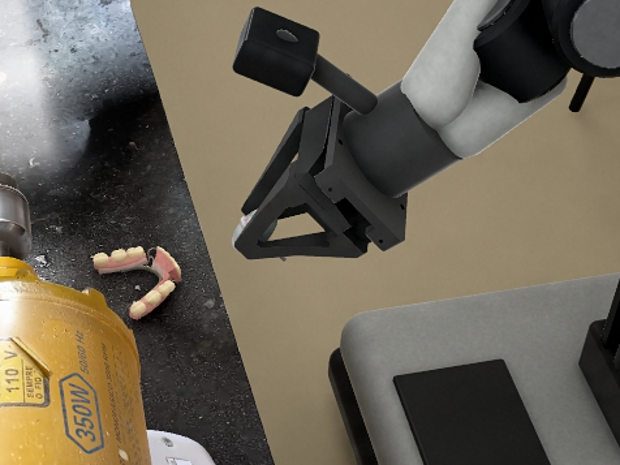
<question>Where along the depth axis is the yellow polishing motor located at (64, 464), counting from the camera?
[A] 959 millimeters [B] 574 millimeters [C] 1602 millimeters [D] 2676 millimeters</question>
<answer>B</answer>
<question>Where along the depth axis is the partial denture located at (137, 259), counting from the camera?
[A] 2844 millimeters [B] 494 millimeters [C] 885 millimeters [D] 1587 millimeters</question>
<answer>C</answer>
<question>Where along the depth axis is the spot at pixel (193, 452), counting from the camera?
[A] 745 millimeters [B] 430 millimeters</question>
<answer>A</answer>
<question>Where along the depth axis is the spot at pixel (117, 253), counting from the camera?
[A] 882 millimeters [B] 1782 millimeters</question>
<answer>A</answer>
